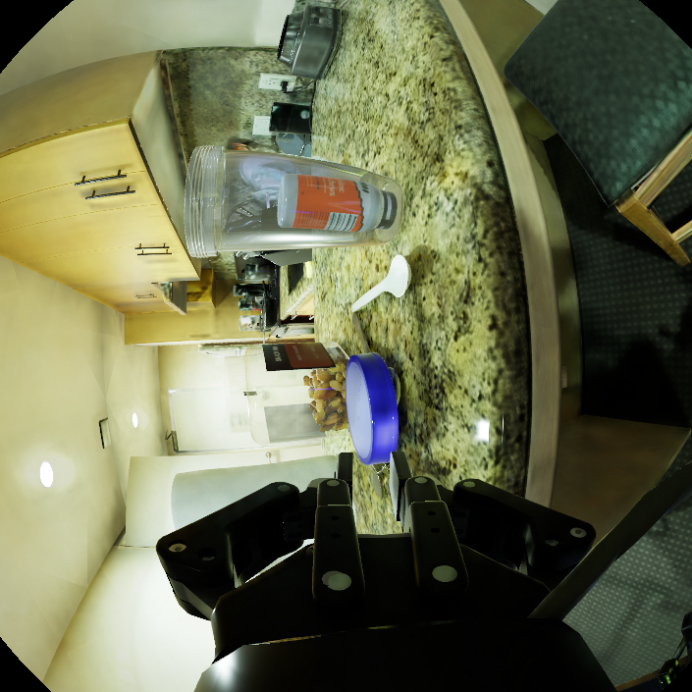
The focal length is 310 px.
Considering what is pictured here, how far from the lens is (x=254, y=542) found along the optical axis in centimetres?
8.8

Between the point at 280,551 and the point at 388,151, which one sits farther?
the point at 388,151

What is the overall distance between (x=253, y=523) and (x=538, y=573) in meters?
0.09

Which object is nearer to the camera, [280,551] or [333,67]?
[280,551]

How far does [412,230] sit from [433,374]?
0.13 metres

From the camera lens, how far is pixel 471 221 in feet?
0.61

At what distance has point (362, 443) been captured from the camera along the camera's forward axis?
298 mm

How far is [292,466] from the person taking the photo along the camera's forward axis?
19.20 inches

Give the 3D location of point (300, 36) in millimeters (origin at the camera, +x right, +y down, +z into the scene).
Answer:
(-98, -629, 410)

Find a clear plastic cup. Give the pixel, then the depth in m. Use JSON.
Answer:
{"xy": [235, 183], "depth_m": 0.203}

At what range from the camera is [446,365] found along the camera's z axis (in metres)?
0.22

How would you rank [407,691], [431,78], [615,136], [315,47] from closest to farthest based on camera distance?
[407,691] → [431,78] → [615,136] → [315,47]

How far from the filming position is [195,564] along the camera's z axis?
0.199 feet

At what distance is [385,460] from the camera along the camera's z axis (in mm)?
282

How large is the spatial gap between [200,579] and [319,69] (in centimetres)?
81.5

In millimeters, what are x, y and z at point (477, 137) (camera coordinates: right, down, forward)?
(92, -149, 175)

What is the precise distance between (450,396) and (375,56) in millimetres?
436

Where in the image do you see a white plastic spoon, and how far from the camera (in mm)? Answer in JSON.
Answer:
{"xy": [392, 282], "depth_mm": 291}

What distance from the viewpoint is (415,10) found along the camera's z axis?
0.19 meters
